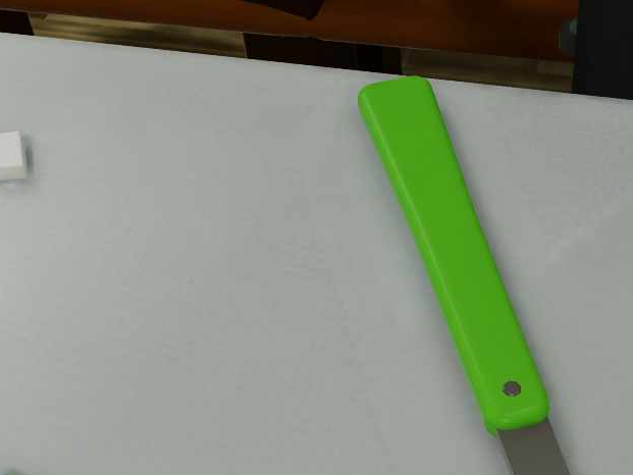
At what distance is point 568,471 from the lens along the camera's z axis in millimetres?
220

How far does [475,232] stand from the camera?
263mm

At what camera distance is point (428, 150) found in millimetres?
285

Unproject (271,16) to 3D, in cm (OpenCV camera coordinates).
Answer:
(-2.4, -12.0, 62.0)

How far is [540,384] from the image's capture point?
0.233 meters

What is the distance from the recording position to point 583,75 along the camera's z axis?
39.8cm

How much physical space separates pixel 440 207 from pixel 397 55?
74.1 cm

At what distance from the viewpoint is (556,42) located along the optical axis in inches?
22.89

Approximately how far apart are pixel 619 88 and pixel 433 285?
6.79 inches

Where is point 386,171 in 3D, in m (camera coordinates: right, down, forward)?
(0.018, -0.017, 0.285)

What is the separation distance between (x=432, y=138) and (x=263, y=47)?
0.369 metres

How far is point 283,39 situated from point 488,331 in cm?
41.4

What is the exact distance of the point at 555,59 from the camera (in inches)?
23.20

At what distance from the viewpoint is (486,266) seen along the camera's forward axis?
0.840ft
